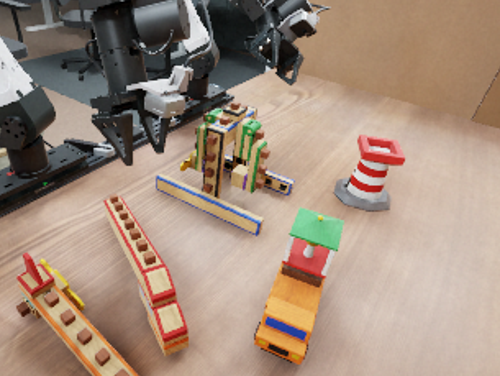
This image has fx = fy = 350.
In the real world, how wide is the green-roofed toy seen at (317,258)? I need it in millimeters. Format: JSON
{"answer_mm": 62}
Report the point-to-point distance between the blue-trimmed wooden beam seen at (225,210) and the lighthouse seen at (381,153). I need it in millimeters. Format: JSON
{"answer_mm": 300}
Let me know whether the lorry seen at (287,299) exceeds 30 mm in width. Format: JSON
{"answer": true}
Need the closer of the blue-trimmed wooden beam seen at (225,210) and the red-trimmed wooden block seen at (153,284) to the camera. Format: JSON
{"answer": "red-trimmed wooden block"}
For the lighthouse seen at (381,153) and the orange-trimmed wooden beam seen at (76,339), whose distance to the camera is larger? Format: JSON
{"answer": "lighthouse"}
